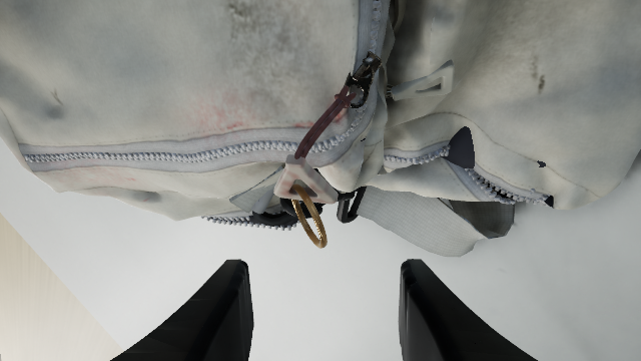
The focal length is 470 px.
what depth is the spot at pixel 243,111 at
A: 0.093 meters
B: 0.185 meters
B: 0.185 meters
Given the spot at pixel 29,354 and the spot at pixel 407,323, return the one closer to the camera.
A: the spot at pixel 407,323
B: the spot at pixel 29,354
A: the spot at pixel 407,323
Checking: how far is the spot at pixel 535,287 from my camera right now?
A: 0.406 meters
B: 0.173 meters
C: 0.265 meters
C: 0.265 meters
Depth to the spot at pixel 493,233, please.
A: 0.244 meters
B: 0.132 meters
A: 0.244 meters
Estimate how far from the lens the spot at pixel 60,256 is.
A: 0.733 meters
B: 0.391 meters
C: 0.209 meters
A: 0.733 meters
